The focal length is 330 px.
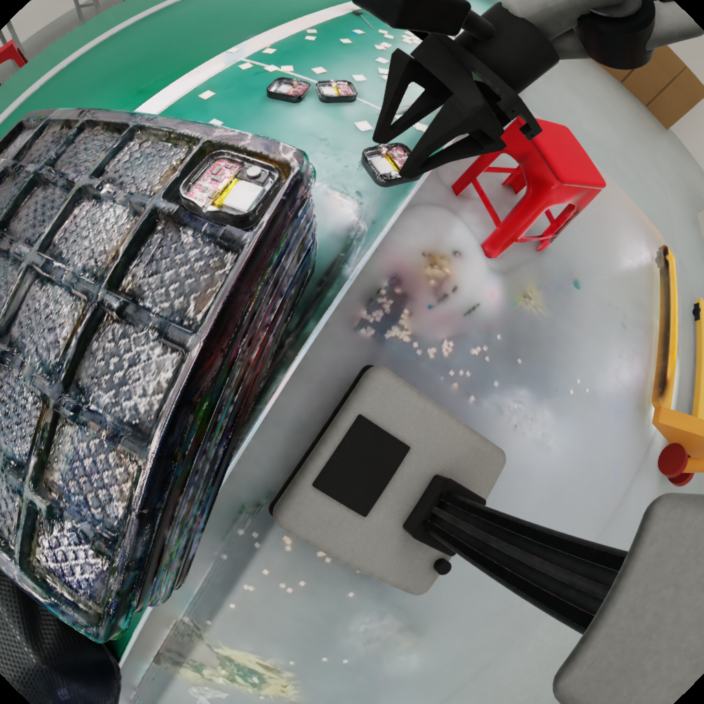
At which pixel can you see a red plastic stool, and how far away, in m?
(577,184), 0.757 m

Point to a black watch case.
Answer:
(335, 95)

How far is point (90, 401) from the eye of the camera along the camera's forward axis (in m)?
0.106

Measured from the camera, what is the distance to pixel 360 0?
3.56 inches

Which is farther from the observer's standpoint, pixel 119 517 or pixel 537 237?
pixel 537 237

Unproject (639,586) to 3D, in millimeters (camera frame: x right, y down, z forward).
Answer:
(180, 146, 110)

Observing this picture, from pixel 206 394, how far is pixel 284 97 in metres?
0.328

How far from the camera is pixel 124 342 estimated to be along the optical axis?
11.7 cm

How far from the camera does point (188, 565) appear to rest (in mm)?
174

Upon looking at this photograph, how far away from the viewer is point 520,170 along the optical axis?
1144 mm

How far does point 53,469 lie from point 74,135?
0.202 m

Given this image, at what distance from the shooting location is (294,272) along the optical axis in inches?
7.43

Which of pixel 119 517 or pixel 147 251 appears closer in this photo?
pixel 119 517

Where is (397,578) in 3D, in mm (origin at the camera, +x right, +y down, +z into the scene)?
(112, 563, 677)

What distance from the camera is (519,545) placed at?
1.224 ft

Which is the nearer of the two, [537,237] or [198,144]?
[198,144]

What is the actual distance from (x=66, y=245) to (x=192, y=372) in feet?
0.339

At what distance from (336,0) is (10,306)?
0.764m

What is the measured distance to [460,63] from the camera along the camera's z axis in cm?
13.4
